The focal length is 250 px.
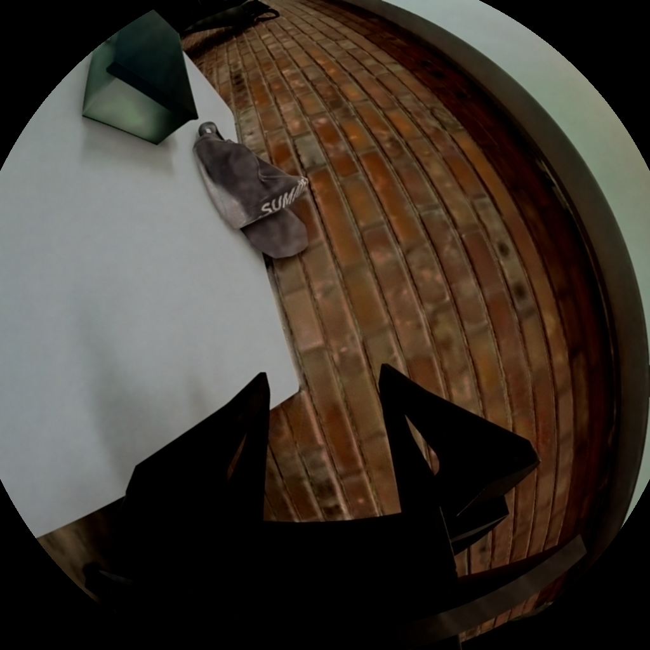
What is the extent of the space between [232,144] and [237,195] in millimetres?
84

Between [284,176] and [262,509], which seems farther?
[284,176]

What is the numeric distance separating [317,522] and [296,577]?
0.012 metres

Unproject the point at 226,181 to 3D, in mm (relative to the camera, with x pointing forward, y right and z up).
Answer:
(296, -141, 206)

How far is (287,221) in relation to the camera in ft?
1.342

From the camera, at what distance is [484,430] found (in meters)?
0.050

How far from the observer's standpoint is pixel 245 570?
0.027 m

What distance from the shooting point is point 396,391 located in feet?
0.294

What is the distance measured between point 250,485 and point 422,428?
7.0cm

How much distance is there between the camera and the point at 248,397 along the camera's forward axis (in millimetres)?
83

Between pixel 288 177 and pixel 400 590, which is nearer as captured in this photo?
pixel 400 590

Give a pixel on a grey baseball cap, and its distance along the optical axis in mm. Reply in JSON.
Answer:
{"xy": [252, 190], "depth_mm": 309}

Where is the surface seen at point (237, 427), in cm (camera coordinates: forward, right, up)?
(6.8, -2.7, -3.1)

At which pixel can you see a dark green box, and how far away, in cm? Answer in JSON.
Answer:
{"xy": [152, 117], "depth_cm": 14.5}

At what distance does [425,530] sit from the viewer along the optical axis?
31 mm

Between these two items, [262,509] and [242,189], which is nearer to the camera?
[262,509]

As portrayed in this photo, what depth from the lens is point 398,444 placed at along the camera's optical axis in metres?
0.090

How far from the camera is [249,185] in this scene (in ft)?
1.001

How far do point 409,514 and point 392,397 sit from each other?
2.39 inches
